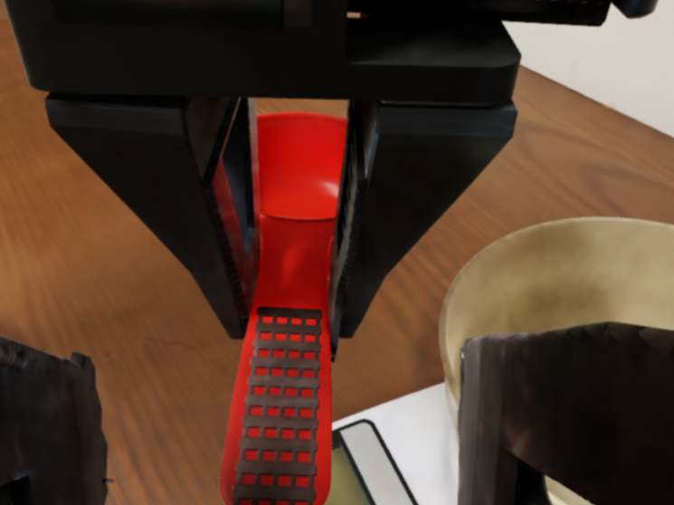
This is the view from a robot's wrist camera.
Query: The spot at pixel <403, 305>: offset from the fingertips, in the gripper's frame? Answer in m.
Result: 0.053m to the right, 0.056m down, 0.307m forward
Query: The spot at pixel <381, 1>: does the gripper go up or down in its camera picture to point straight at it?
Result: Up
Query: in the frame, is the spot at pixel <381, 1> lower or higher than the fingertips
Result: Higher
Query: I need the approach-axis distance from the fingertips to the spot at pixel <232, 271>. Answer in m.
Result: Roughly 0.046m
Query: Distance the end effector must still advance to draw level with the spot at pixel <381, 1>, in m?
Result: Roughly 0.030m
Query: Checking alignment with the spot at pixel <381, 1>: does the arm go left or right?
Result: Right
